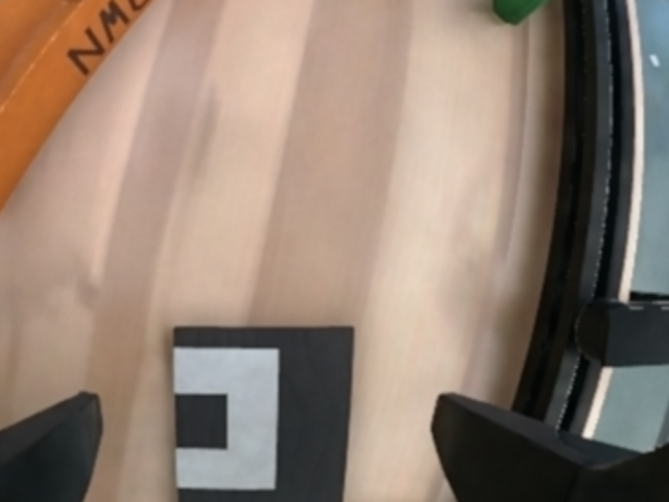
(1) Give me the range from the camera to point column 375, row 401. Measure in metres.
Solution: 0.137 m
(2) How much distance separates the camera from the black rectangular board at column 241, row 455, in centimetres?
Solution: 12.4 cm
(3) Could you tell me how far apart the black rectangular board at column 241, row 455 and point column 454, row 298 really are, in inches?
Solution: 3.1 in
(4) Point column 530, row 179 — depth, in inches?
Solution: 5.9 in
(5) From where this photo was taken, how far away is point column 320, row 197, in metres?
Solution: 0.135 m
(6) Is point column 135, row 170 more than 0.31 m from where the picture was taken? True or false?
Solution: false
